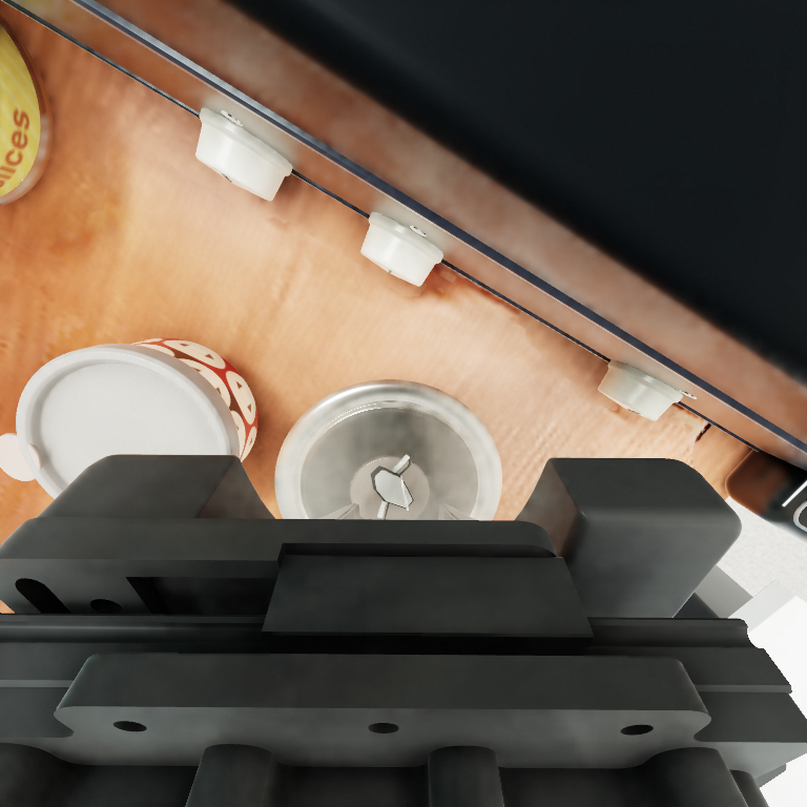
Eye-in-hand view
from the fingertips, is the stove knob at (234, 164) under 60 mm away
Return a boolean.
False
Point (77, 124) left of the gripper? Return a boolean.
True
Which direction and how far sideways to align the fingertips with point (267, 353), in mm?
left by 53
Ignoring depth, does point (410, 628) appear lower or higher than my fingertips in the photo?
Lower
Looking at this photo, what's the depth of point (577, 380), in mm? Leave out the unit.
158
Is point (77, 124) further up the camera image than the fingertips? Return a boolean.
True
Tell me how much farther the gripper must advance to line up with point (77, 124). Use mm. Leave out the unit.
47
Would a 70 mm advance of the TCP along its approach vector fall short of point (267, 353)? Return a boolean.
False
